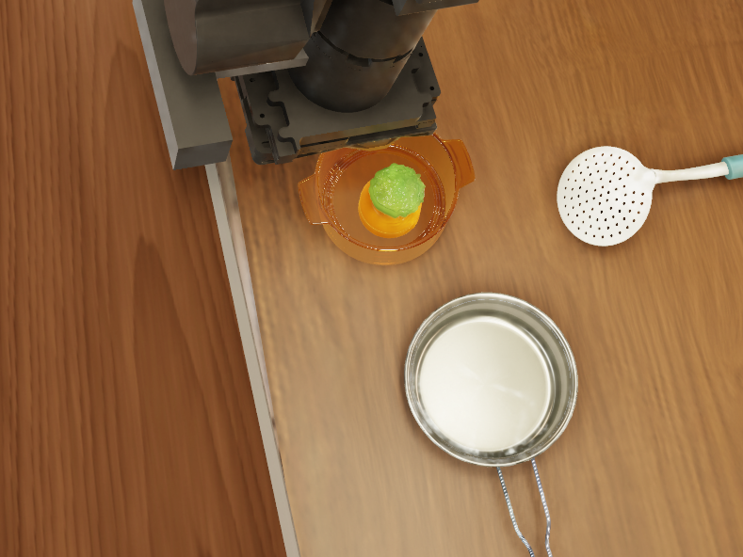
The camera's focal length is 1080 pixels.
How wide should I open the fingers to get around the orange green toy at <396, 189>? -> approx. 4 cm
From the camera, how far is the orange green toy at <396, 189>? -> approx. 61 cm
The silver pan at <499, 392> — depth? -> approx. 62 cm
